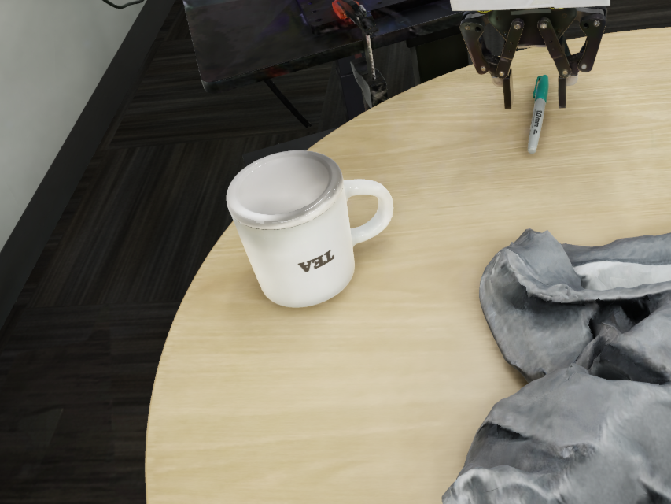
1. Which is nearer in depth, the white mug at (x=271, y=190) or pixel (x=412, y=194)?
The white mug at (x=271, y=190)
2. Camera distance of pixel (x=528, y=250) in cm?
Roughly 70.4 cm
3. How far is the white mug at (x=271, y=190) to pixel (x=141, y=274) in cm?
Roughly 137.0 cm
